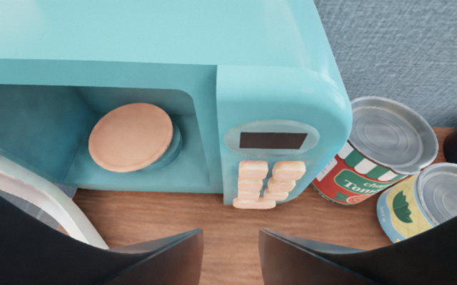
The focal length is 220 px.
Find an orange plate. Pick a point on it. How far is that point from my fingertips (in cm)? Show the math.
Where the fingertips would meet: pixel (231, 236), depth ≈ 10.3 cm
Orange plate: pixel (124, 126), depth ≈ 21.7 cm
Ahead = object depth - fingertip depth = 21.7 - 10.3 = 11.4 cm
Right of the fingertips ≈ -10.5 cm
Down from the fingertips ≈ -6.1 cm
Straight-line distance = sqrt(ahead^2 + right^2 + down^2) = sqrt(11.4^2 + (-10.5)^2 + (-6.1)^2) = 16.7 cm
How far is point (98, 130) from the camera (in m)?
0.214
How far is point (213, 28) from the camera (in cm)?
9.7
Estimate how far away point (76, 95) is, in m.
0.219
